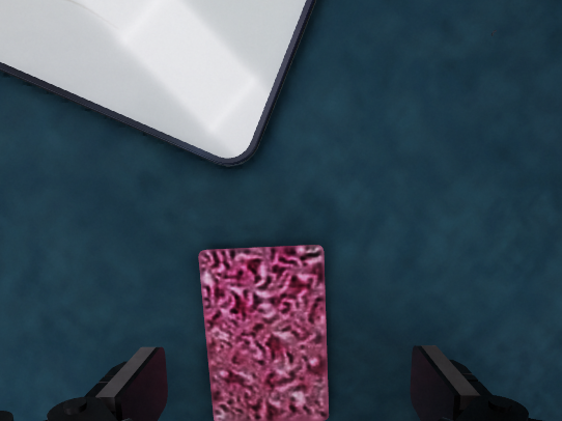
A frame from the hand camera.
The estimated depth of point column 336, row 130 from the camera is 0.19 m.
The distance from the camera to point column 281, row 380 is 0.19 m.
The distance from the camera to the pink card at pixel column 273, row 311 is 0.19 m.
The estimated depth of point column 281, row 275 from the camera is 0.19 m.
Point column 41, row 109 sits 0.19 m from the camera.
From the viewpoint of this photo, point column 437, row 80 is 0.18 m away.
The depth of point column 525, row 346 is 0.19 m.
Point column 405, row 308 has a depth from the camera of 0.19 m.
